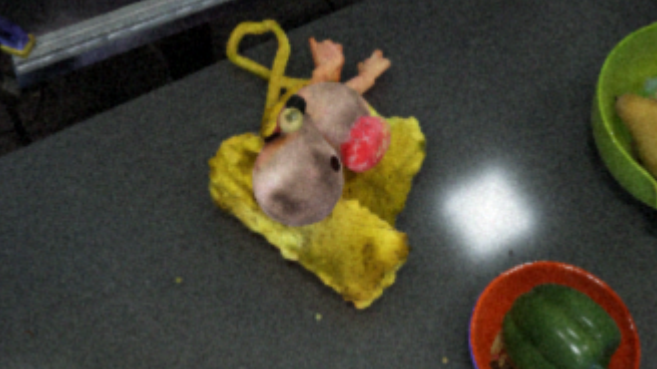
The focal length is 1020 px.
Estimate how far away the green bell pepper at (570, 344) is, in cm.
79.2
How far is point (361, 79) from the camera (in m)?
0.963
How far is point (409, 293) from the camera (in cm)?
89.4
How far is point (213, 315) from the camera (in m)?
0.880
